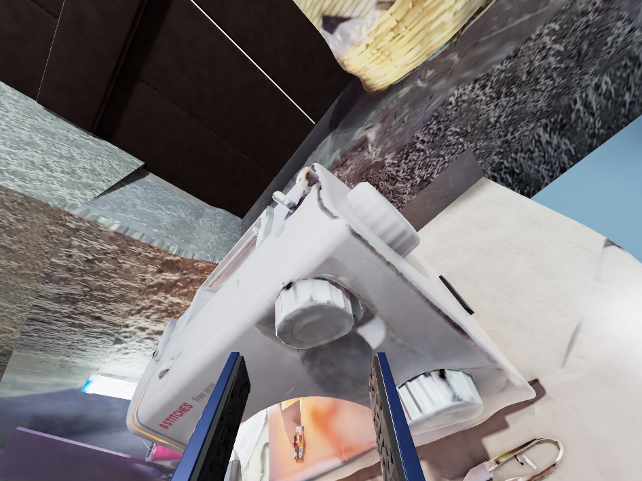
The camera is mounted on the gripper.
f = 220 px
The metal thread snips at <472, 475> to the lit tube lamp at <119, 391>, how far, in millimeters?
646
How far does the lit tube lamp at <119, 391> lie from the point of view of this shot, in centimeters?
47.9
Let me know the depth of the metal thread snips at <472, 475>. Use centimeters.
22.0
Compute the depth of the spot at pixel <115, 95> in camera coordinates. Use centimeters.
38.9
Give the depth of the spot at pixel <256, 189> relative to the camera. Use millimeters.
530
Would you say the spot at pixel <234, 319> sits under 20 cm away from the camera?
Yep.
